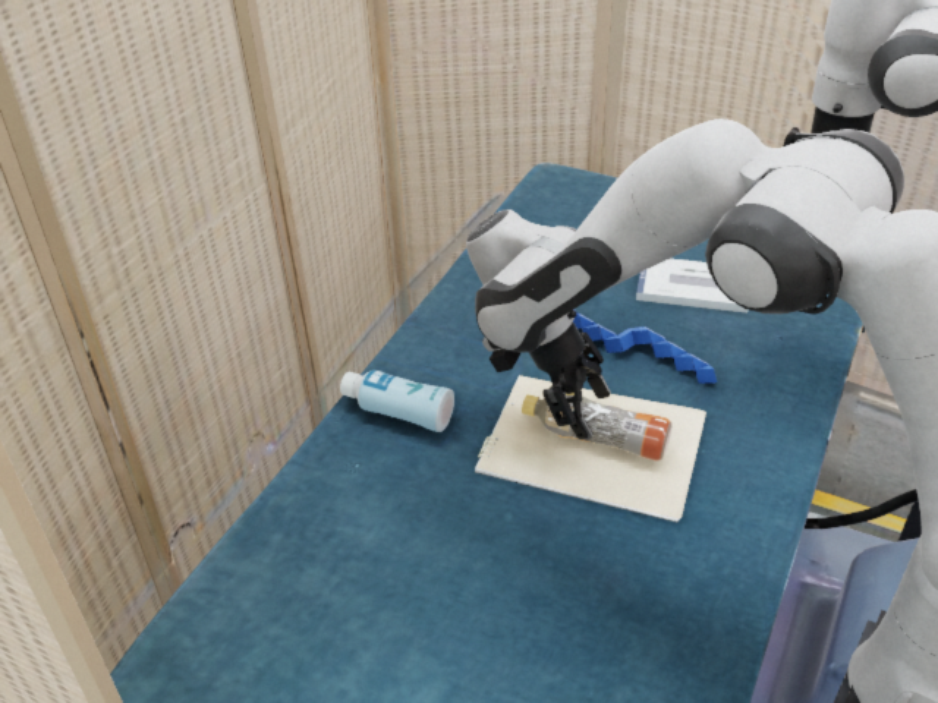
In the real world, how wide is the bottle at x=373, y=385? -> 0.2 feet
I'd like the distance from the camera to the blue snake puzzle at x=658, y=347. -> 5.2 feet
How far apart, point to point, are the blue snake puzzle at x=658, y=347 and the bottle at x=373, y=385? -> 1.5 feet
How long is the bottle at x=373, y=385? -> 0.5 feet
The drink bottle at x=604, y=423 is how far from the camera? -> 4.6 feet
